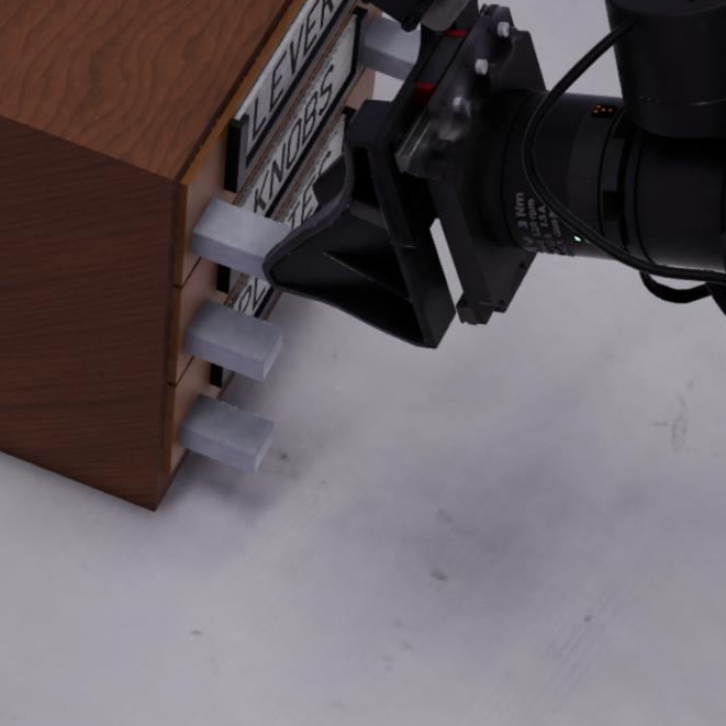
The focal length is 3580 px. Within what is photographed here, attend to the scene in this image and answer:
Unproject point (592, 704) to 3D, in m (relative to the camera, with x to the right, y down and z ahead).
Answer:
(0.091, 0.136, 1.423)

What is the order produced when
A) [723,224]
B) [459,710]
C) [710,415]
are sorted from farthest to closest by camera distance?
[710,415], [459,710], [723,224]

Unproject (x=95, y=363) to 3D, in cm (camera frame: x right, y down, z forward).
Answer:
(-10.5, 0.0, 140.5)

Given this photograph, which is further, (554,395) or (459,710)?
(554,395)

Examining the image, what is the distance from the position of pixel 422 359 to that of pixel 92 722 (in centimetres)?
23.0

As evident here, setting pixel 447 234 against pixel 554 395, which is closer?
pixel 447 234

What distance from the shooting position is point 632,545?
147.3 centimetres

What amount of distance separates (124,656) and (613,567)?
20.5cm

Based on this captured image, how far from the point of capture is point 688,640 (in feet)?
4.743

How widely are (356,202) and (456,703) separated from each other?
0.256 metres

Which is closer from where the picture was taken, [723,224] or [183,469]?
[723,224]

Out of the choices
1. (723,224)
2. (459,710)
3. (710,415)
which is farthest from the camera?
(710,415)

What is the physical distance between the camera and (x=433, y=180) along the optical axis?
4.040 feet

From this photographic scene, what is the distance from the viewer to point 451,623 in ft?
4.731

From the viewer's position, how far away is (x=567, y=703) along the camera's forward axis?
1.422m

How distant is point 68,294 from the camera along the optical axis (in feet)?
4.525

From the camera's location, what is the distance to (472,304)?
1.271 meters

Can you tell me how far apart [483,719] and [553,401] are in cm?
16.5

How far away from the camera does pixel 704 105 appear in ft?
3.867

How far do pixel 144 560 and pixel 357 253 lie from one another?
21.3 cm

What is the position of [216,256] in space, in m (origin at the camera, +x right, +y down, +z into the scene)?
(-0.055, -0.040, 1.343)

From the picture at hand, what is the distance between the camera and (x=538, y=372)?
152.6cm
